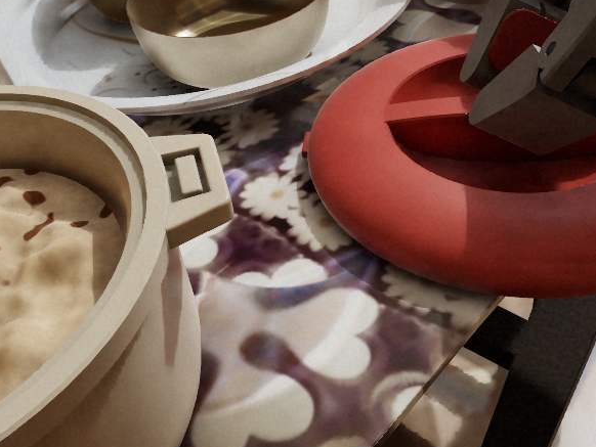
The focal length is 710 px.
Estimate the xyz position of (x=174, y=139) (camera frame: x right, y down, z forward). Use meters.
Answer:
(-0.044, -0.030, 0.246)

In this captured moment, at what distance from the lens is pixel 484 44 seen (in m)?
0.331

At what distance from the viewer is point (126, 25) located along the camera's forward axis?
0.495 meters

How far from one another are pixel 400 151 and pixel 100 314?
172 mm

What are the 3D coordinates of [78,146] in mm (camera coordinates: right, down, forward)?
(-85, -30, 269)

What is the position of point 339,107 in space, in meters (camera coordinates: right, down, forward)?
(0.021, -0.058, 0.354)

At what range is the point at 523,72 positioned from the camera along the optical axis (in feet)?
0.921

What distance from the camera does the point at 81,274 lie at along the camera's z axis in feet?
0.779

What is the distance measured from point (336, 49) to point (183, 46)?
0.083 m

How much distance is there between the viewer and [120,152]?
0.249 metres

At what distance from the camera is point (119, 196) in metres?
0.260

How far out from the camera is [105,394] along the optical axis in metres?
0.196

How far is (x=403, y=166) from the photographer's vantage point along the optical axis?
31.2cm

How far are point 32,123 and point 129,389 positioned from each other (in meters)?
0.127

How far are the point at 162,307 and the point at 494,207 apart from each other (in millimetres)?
143

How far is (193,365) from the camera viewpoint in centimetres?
25.1
